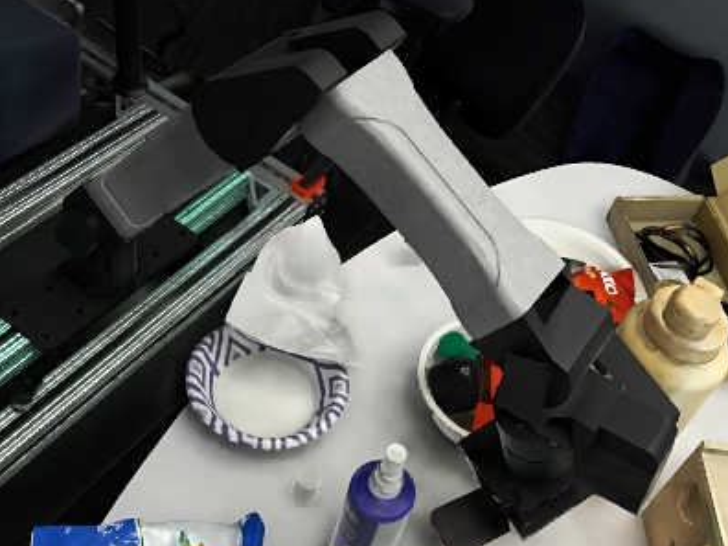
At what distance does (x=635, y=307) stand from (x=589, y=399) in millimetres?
209

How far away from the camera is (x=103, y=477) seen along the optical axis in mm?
834

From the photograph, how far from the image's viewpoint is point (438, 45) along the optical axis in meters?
1.704

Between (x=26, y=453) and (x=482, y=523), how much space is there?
39.5cm

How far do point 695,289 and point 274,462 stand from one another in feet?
1.331

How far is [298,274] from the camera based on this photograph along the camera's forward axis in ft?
3.307

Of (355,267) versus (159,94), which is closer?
(355,267)

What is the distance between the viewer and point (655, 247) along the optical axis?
112.0 centimetres

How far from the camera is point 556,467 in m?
0.689

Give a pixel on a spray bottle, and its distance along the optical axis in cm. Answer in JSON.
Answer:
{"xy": [364, 519], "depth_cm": 70.7}

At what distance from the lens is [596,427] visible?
0.597 meters

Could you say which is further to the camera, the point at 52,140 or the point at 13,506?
the point at 52,140

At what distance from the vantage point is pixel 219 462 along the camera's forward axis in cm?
85.8

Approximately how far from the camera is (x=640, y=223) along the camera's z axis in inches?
46.13

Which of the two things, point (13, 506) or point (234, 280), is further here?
point (234, 280)

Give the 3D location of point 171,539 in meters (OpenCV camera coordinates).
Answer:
(-0.145, 0.202, 0.714)

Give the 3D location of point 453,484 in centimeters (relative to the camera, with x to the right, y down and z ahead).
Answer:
(8.5, 20.1, 88.2)

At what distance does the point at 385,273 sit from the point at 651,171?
141.7 centimetres
